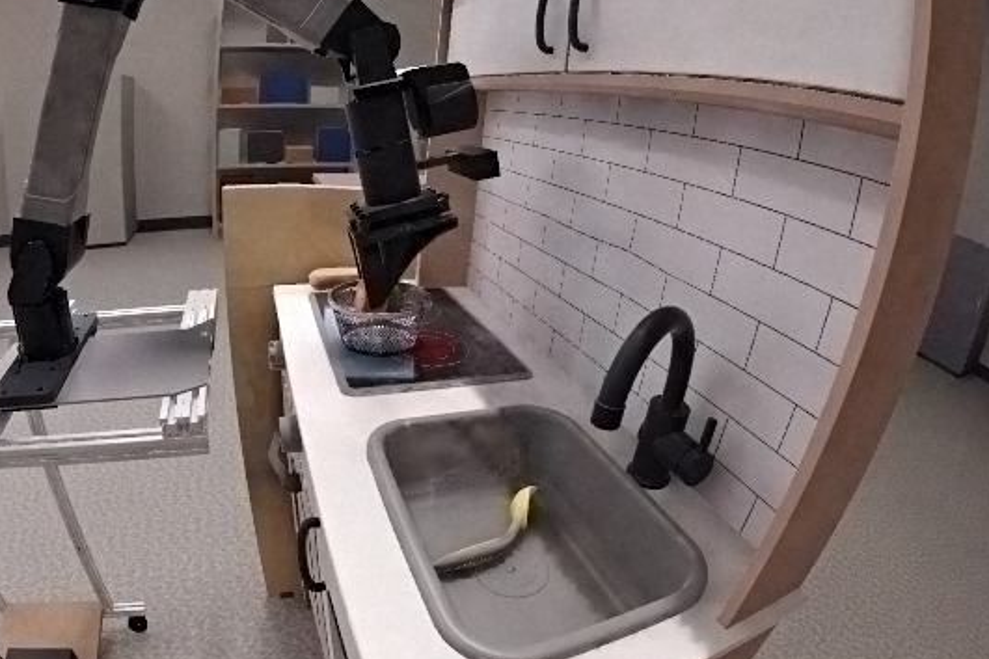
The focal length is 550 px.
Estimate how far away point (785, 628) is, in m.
1.013
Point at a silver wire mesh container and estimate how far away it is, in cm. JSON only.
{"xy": [397, 349], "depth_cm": 54.9}
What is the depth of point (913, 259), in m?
0.185
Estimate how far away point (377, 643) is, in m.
0.256
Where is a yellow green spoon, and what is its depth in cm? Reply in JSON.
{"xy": [520, 501], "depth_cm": 43.2}
